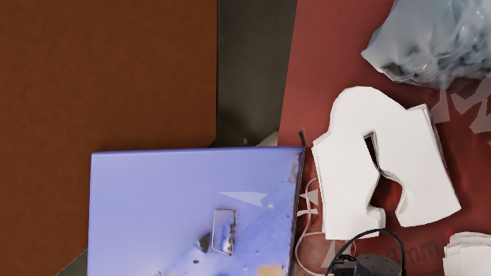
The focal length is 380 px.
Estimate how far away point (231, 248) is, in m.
0.701
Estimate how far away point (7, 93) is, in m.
0.703
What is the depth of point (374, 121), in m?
0.635
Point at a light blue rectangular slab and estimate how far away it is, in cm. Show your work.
Pixel: (166, 243)
Endpoints: (89, 221), (296, 221)
Apparent span = 296 − 89 = 207 px
Real span ≈ 38.3 cm
Distance = focal length × real span / apparent span = 380 × 38.3 / 207 = 70.3 cm
